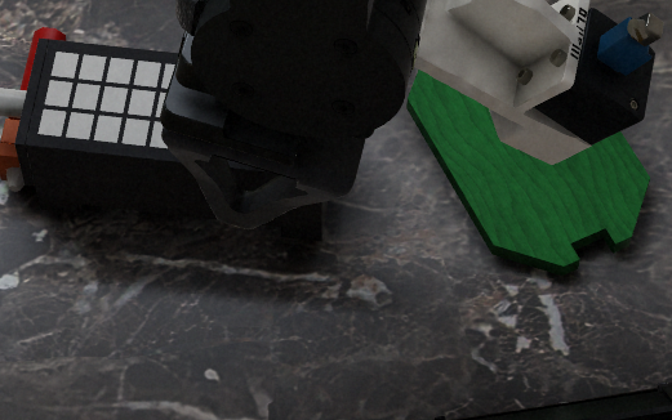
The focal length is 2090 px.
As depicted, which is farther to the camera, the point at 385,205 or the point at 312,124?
the point at 385,205

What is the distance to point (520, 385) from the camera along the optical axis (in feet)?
2.59

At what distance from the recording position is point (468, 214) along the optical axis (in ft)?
2.70

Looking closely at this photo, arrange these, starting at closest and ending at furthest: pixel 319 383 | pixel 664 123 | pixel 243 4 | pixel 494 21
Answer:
pixel 243 4, pixel 494 21, pixel 319 383, pixel 664 123

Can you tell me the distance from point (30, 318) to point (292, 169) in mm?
188

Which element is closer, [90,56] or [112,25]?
[90,56]

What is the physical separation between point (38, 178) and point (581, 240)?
21.1 cm

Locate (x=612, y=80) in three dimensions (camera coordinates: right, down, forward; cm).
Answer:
(8.8, -4.1, 66.3)

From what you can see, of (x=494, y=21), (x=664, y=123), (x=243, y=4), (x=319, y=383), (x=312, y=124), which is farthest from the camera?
(x=664, y=123)

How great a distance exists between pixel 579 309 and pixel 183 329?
15.2 cm

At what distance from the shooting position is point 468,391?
0.79 metres

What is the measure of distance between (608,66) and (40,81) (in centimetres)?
23.7

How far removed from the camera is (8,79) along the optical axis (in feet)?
2.80

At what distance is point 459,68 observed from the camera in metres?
0.66

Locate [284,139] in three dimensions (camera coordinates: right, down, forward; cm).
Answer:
(-1.6, -2.2, 65.1)

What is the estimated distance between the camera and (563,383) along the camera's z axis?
2.592 feet

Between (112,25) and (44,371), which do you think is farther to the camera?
(112,25)

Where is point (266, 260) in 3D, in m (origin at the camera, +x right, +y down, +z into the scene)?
(-0.027, 0.020, 0.814)

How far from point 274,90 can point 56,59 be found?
10.52 inches

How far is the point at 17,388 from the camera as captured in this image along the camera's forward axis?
2.581 feet

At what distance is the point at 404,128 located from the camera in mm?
843

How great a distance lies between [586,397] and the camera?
787mm

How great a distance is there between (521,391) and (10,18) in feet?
0.87
